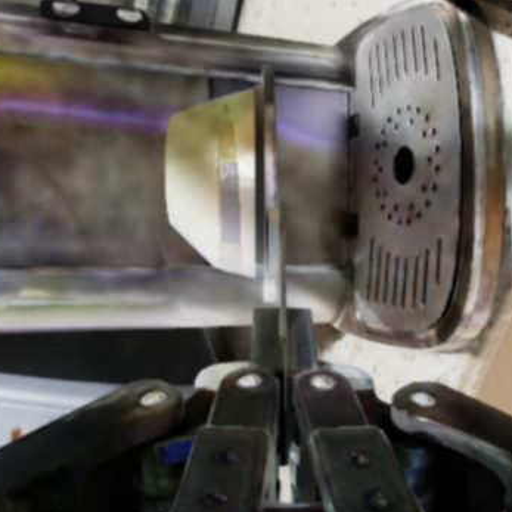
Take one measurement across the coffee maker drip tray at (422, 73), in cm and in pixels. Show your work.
Real span ≈ 15.1 cm
Edges: (404, 330), (407, 8)
Apparent span = √((407 − 404)² + (330 − 8)²) = 322 px
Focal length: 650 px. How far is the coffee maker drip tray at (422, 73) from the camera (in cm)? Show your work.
Depth = focal length × real span ÷ apparent span = 650 × 15.1 ÷ 322 = 30.5 cm
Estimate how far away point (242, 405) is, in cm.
11.8
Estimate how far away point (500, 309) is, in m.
0.285
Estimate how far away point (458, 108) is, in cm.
27.1
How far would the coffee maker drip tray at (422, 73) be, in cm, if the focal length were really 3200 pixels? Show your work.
Depth = focal length × real span ÷ apparent span = 3200 × 15.1 ÷ 322 = 150.1 cm
